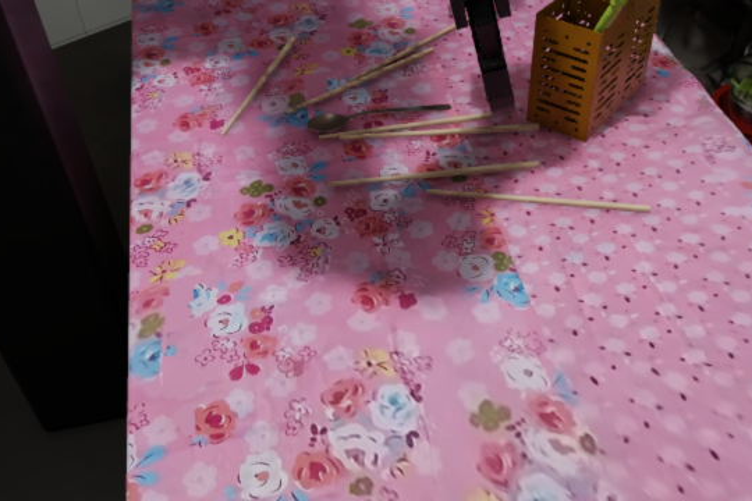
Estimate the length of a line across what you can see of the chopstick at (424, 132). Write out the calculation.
True size: about 22.3 cm
Endpoints: (338, 137), (538, 126)
Apparent size = sqrt((538 - 338)^2 + (137 - 126)^2) = 200 px
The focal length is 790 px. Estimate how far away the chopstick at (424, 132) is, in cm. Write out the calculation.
Distance from the camera = focal length * true size / apparent size = 790 * 22.3 / 200 = 88.1 cm
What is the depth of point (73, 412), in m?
1.140
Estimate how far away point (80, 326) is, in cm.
103.4
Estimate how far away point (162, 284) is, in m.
0.712
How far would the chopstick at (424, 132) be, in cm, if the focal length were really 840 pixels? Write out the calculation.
Distance from the camera = focal length * true size / apparent size = 840 * 22.3 / 200 = 93.7 cm
